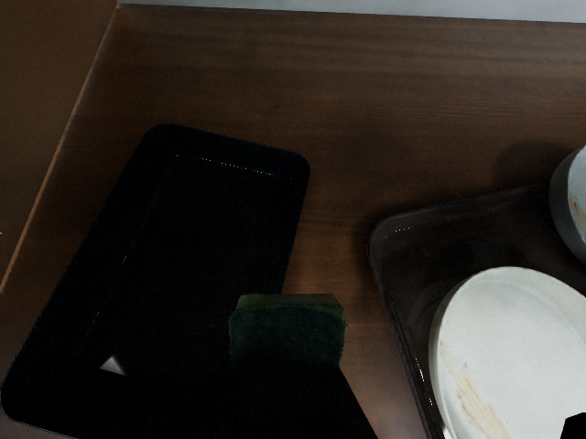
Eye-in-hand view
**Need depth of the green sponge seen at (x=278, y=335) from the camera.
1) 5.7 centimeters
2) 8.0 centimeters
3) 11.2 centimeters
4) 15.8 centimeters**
2

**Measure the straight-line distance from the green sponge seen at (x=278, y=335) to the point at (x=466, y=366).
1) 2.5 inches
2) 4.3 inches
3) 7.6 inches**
3

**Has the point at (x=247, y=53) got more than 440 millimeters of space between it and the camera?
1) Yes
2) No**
2

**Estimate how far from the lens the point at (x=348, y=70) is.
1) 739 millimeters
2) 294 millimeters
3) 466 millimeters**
2

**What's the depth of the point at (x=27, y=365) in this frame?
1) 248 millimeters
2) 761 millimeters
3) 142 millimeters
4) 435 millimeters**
3

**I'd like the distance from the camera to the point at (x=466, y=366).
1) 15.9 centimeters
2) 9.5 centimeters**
1

